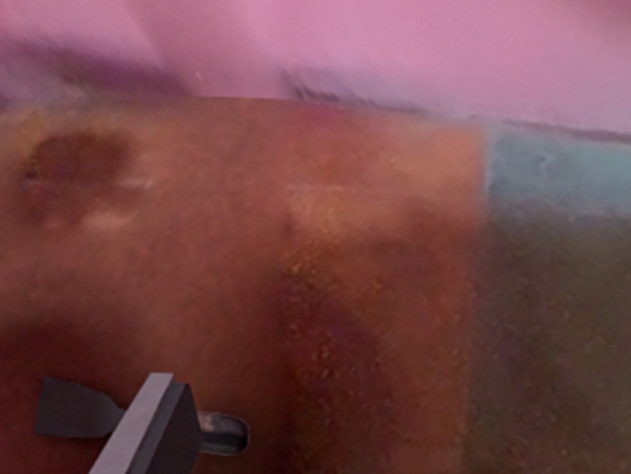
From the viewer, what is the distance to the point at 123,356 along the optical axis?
54.7cm

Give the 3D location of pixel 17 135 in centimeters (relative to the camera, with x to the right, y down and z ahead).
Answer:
(-30.6, -10.7, 66.1)

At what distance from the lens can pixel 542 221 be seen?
529 mm

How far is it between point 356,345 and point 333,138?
0.183 m

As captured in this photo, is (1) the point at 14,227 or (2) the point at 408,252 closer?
(2) the point at 408,252

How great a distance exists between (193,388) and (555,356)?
27.9cm

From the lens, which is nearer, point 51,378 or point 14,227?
point 51,378

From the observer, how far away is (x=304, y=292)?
1.774ft

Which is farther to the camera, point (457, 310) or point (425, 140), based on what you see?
point (425, 140)

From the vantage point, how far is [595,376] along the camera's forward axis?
47.4cm

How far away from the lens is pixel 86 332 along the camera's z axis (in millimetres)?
562

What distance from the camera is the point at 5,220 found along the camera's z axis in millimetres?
624

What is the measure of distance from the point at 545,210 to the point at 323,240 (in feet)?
0.592

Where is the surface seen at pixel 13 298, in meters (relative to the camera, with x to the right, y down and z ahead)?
(-0.277, 0.049, 0.589)

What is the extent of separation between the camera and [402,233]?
545 millimetres

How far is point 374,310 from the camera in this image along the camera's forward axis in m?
0.525

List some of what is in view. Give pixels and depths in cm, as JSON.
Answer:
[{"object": "scraper", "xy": [86, 419], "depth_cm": 52.6}]

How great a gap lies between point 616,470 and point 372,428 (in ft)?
0.601
